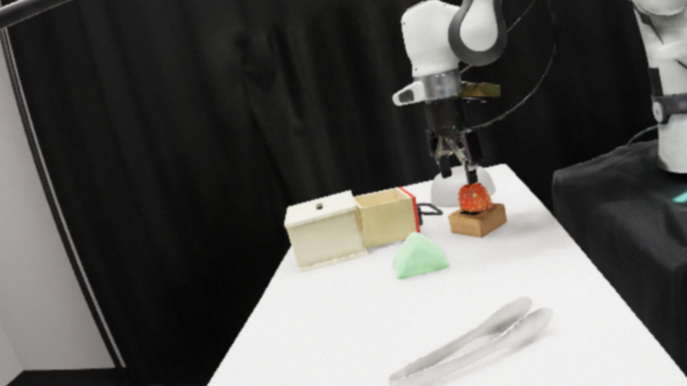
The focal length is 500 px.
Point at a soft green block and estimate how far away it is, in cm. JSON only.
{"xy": [416, 259], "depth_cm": 84.9}
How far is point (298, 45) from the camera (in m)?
1.611
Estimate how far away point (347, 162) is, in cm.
170.0
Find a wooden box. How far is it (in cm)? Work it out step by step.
Position in the image: (313, 224)
Opposite edges: (290, 241), (356, 223)
Size in pixels = √((356 − 290)² + (241 − 223)²) = 68 px
Real size ≈ 13.9 cm
Depth = focal length × real size / size in pixels = 500 × 13.9 / 68 = 102.2 cm
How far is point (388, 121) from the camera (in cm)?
164.6
